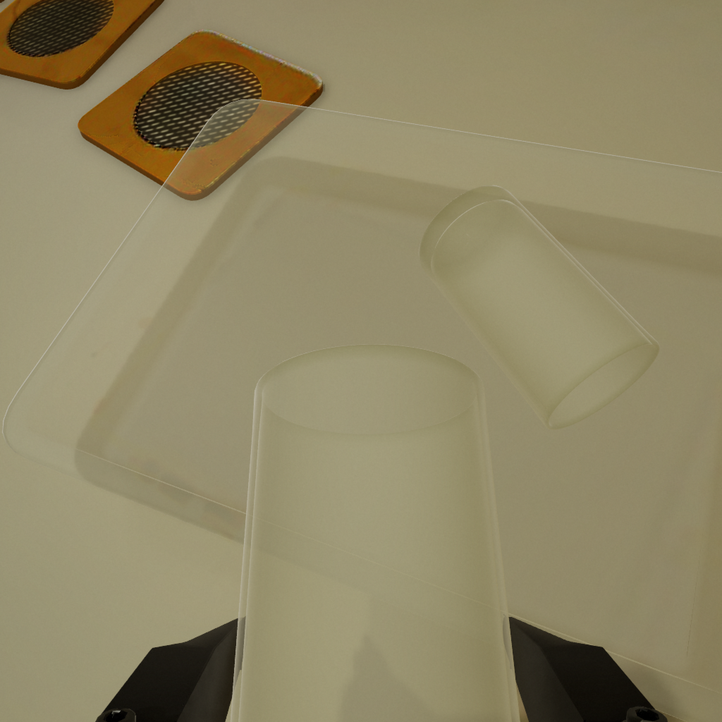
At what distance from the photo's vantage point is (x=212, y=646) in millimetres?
117

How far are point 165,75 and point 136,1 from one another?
0.406 ft

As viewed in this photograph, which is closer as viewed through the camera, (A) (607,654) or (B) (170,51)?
(A) (607,654)

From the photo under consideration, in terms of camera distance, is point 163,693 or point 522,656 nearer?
point 163,693

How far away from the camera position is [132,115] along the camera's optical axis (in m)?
0.472

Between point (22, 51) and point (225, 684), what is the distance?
604mm

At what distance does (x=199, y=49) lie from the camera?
50.4cm

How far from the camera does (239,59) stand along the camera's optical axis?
49.0cm

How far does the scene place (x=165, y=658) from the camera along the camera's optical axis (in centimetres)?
11.1

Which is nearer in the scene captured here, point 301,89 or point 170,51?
point 301,89

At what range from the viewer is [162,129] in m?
0.461

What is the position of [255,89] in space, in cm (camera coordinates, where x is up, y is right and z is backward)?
(21.0, -8.2, -47.1)

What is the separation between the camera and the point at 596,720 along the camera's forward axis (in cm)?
9.1

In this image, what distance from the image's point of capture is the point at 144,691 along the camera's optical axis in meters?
0.100

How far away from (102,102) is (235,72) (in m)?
0.109

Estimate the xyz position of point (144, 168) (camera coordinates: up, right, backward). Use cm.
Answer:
(14.0, -15.7, -44.0)

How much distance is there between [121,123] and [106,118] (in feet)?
0.052
